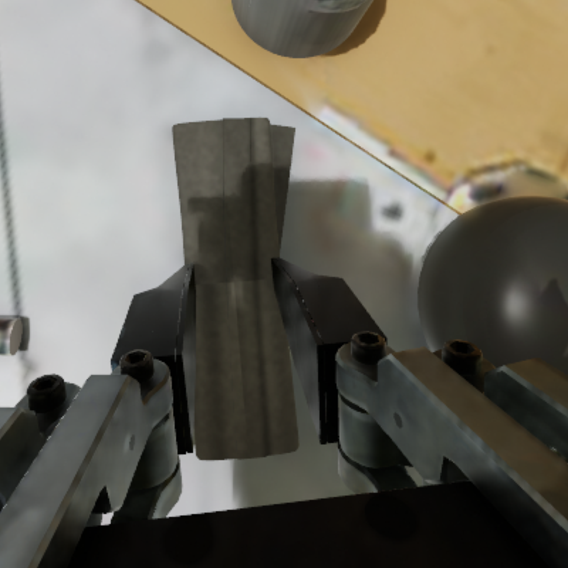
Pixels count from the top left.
What distance is the spot at <354, 430> from the camera at? Roughly is fine. -> About 8 cm
i need the depth for the spot at <399, 158>
Roughly is fine. -> About 17 cm
How far into the scene is the spot at <504, 171>, counting from the camera? Roughly is fine. -> About 18 cm
Which is farther out, the spot at <186, 16> or the spot at <560, 30>? -> The spot at <560, 30>
So how far away from us is the spot at <242, 372> in this picture? Roughly is fine. -> About 14 cm
How far is the spot at <521, 208> from where the picture was taken? Roughly is fine. -> About 16 cm
